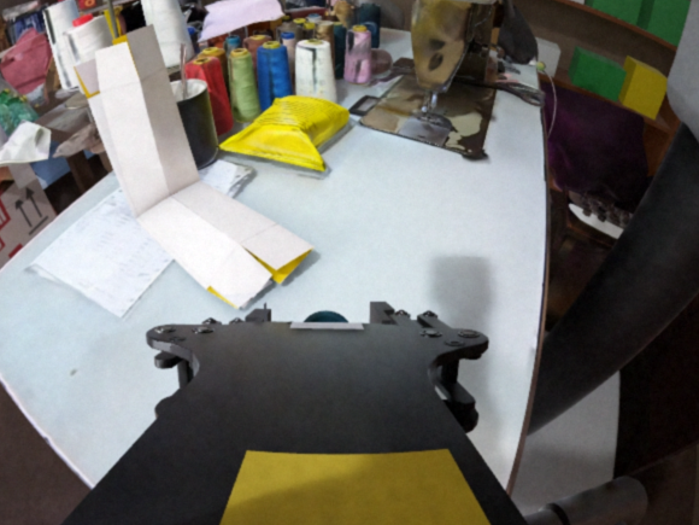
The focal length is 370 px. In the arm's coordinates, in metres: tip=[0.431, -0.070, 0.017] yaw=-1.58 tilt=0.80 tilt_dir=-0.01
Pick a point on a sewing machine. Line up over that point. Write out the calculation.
Sewing machine: at (453, 50)
Spot straight below the gripper: (322, 401)
Error right in the picture ~ 0.166 m
Error up in the picture ~ 0.375 m
Picture right, in the arm's axes = (cos(yaw), sin(yaw)) = (cos(-1.58), sin(-1.58)) = (-0.009, -1.000)
Picture up, in the arm's axes = (-sin(yaw), cos(yaw)) = (1.000, -0.009)
Move = error right * picture right + error up * picture up = 0.166 * (-0.009, -1.000) + 0.375 * (1.000, -0.009) = (0.374, -0.169) m
Target = tip + move = (0.431, -0.070) + (0.374, -0.169) = (0.805, -0.239) m
Distance to move = sqrt(0.374**2 + (-0.169)**2) = 0.410 m
Lined up before the move (within 0.02 m)? 0.410 >= 0.02, so no
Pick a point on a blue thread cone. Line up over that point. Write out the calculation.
Blue thread cone: at (274, 75)
Spot straight below the gripper: (322, 401)
Error right in the picture ~ -0.071 m
Error up in the picture ~ 0.423 m
Picture right, in the arm's axes = (cos(yaw), sin(yaw)) = (cos(-1.58), sin(-1.58)) = (-0.009, -1.000)
Picture up, in the arm's axes = (-sin(yaw), cos(yaw)) = (1.000, -0.009)
Move = error right * picture right + error up * picture up = -0.071 * (-0.009, -1.000) + 0.423 * (1.000, -0.009) = (0.424, 0.067) m
Target = tip + move = (0.431, -0.070) + (0.424, 0.067) = (0.855, -0.003) m
Distance to move = sqrt(0.424**2 + 0.067**2) = 0.429 m
Lined up before the move (within 0.02 m)? 0.429 >= 0.02, so no
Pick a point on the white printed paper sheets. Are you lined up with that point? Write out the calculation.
White printed paper sheets: at (123, 256)
Spot straight below the gripper: (322, 401)
Error right in the picture ~ -0.197 m
Error up in the picture ~ 0.132 m
Picture right, in the arm's axes = (cos(yaw), sin(yaw)) = (cos(-1.58), sin(-1.58)) = (-0.009, -1.000)
Picture up, in the arm's axes = (-sin(yaw), cos(yaw)) = (1.000, -0.009)
Move = error right * picture right + error up * picture up = -0.197 * (-0.009, -1.000) + 0.132 * (1.000, -0.009) = (0.134, 0.196) m
Target = tip + move = (0.431, -0.070) + (0.134, 0.196) = (0.565, 0.126) m
Distance to move = sqrt(0.134**2 + 0.196**2) = 0.237 m
Lined up (within 0.02 m)? 0.237 >= 0.02, so no
